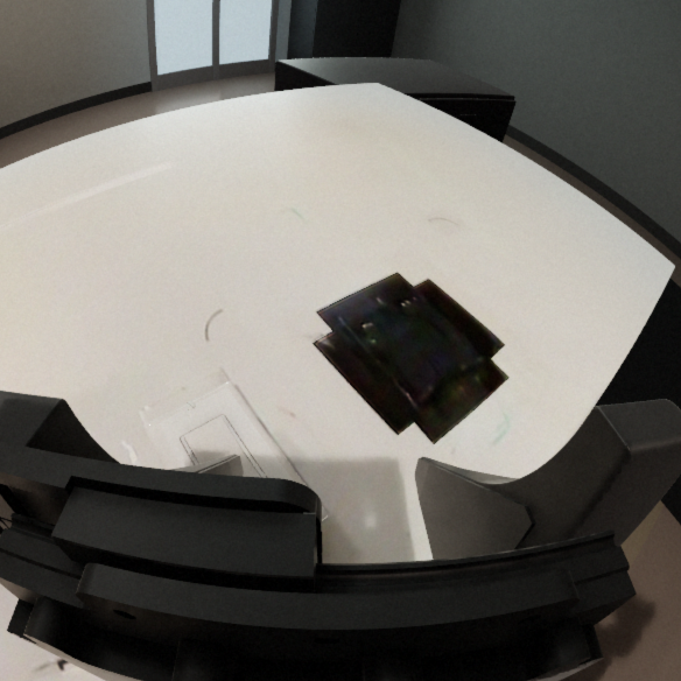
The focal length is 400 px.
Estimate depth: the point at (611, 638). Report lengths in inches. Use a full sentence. In camera coordinates, the point at (611, 638) has a depth of 29.1 in.
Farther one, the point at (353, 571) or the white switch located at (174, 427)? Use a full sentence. Out of the point at (353, 571) and the white switch located at (174, 427), the one further from the camera is the white switch located at (174, 427).
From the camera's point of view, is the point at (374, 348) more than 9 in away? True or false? True
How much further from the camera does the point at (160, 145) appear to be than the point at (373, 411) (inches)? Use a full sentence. The point at (160, 145) sits deeper in the scene than the point at (373, 411), by 9.4 in.
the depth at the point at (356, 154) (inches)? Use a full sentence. From the viewpoint of this photo, the point at (356, 154) is 22.0 in away.
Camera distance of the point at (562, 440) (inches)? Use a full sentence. The distance between the lens and the point at (562, 440) is 11.5 in.
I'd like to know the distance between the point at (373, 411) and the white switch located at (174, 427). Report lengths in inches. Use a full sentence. The distance separating the point at (373, 411) and the white switch located at (174, 427) is roughly 5.5 in.
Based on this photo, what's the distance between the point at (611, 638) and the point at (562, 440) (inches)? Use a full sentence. The point at (611, 638) and the point at (562, 440) sit about 42.2 in from each other.
